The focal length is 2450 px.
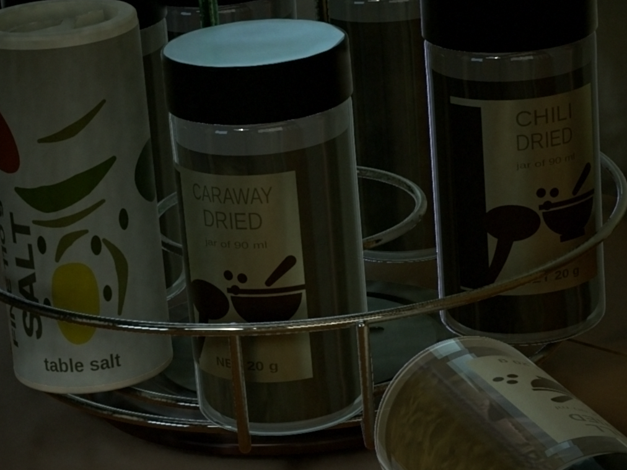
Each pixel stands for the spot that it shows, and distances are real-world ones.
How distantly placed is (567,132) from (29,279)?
0.452 ft

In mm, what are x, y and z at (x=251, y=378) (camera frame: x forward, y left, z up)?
(576, 15, -34)

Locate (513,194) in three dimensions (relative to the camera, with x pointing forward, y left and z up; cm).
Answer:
(60.8, -4.9, 1.0)

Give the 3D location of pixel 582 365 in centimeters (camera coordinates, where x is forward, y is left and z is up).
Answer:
(65.4, -7.2, -3.5)

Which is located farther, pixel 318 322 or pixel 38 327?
pixel 38 327

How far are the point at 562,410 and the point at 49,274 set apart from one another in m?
0.147

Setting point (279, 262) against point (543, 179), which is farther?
point (543, 179)

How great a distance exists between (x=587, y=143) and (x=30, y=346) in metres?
0.148

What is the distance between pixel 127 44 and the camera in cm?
59.5

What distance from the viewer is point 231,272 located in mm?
568

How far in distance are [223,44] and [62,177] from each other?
0.182ft

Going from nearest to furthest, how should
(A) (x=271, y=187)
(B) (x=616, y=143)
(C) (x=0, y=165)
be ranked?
(A) (x=271, y=187) → (C) (x=0, y=165) → (B) (x=616, y=143)

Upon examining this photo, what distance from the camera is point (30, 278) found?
60.6cm

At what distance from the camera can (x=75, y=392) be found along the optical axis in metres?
0.613

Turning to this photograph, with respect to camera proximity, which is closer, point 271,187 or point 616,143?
point 271,187

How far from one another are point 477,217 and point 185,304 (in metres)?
0.118

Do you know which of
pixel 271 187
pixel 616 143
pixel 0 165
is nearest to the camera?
pixel 271 187

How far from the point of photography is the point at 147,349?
2.023 feet

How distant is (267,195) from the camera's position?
56.0 cm

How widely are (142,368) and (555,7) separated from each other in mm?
137

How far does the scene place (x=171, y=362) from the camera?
2.151ft

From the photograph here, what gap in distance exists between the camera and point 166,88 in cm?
56.6

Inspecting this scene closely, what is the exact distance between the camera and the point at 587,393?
63.6cm
